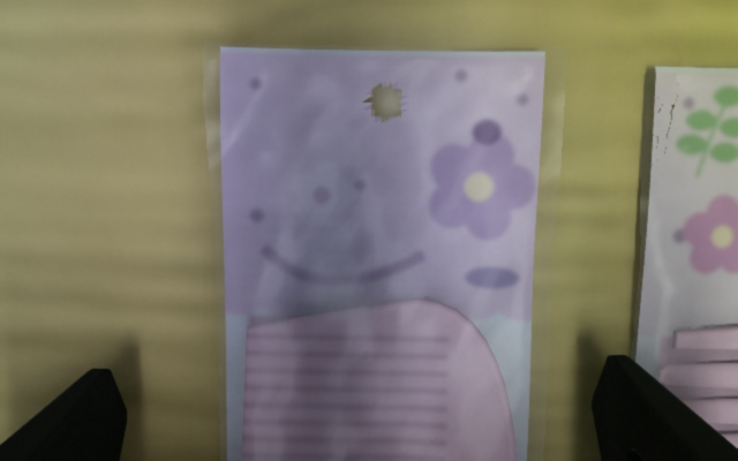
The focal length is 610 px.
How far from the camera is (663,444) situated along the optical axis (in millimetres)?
84

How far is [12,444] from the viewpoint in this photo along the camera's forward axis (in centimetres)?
8.3

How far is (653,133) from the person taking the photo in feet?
0.357

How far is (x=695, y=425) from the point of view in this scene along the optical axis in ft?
0.270

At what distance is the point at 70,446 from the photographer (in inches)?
3.57

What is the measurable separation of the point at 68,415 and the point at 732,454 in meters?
0.091

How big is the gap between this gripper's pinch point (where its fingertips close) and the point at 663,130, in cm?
7.1

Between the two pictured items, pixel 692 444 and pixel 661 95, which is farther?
pixel 661 95

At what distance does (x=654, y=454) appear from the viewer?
0.086 m

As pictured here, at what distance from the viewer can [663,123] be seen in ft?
0.357

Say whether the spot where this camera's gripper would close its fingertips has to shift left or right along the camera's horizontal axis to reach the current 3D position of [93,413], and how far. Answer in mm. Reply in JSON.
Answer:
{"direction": "left", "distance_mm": 42}

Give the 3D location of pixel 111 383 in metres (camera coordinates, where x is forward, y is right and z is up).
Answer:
(0.105, -0.044, -0.026)

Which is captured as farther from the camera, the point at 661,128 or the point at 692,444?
the point at 661,128

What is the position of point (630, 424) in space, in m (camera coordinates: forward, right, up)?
(0.094, 0.040, -0.030)

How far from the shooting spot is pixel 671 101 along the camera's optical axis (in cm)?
10.9

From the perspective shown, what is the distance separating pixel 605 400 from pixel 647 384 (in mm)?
13

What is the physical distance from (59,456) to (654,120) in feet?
0.364

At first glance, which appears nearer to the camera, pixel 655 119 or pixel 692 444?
pixel 692 444

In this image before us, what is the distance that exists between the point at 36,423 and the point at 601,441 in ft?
0.297

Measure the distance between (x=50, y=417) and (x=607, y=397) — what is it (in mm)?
88

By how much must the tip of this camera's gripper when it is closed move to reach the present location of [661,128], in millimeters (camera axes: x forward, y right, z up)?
(1, 54, 45)

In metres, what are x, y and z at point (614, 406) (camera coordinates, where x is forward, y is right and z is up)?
(0.100, 0.040, -0.029)

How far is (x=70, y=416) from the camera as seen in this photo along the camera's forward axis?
91 millimetres
